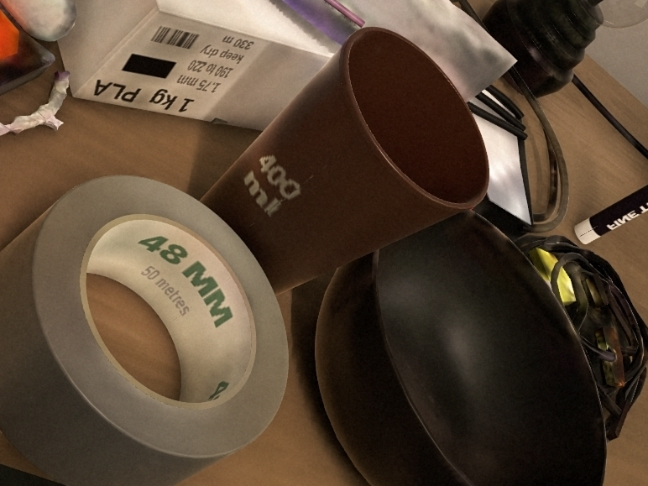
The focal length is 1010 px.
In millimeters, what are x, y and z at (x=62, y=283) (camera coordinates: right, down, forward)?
(-89, 14, 349)

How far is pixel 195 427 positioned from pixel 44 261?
78 mm

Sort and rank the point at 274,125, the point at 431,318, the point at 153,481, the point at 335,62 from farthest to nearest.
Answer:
the point at 431,318 → the point at 274,125 → the point at 335,62 → the point at 153,481

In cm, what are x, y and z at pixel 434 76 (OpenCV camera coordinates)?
(4.9, -7.3, 44.1)

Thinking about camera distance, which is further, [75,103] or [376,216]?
[75,103]

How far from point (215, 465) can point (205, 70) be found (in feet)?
0.60

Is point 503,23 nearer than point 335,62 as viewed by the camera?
No

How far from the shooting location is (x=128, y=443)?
0.34m

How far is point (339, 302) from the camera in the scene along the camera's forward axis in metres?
0.45

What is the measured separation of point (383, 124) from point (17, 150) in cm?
16.0

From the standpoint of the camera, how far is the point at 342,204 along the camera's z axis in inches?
15.60

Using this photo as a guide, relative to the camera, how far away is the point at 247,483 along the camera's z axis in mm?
428

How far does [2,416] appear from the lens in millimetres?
355

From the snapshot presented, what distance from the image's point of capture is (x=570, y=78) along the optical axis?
0.84 m

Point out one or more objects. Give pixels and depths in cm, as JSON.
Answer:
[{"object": "marker", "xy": [607, 218], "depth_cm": 76.4}, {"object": "brown cup", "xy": [384, 165], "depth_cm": 37.6}, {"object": "bowl", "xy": [449, 434], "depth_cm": 53.7}, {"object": "crumpled strip", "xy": [42, 115], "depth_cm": 43.7}]

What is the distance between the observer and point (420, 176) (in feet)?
1.48

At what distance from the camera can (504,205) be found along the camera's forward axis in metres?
0.65

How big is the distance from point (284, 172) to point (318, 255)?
40 mm
